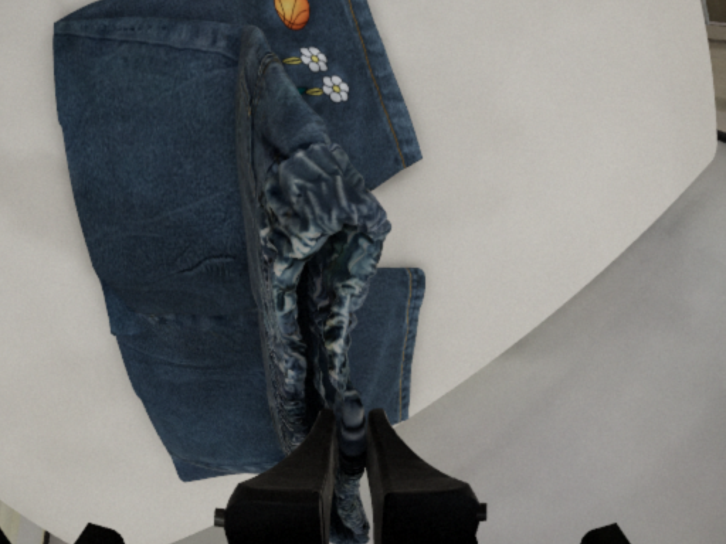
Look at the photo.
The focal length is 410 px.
The blue denim pants at column 220, row 187 sits 221mm from the camera.
The surface at column 557, row 33 sits 324mm from the camera.
The surface at column 626, row 442 sits 347mm from the camera.
